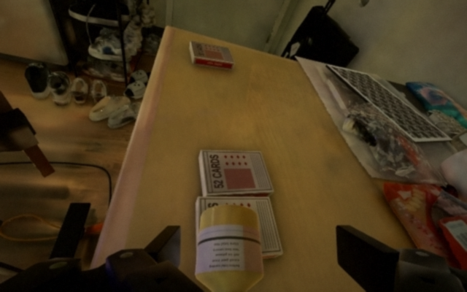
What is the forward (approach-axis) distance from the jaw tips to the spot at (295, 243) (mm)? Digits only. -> 129
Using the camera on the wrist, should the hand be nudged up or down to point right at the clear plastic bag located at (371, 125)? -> up
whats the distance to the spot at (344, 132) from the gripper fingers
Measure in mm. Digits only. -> 389
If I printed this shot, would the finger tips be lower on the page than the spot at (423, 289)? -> no
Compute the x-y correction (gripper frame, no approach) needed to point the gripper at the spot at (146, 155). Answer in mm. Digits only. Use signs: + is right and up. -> [-127, 56]
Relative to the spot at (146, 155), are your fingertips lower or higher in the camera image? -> lower
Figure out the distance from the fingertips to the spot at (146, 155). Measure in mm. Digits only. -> 193
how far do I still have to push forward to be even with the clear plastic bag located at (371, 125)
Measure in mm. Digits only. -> 257
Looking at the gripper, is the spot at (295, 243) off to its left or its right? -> right
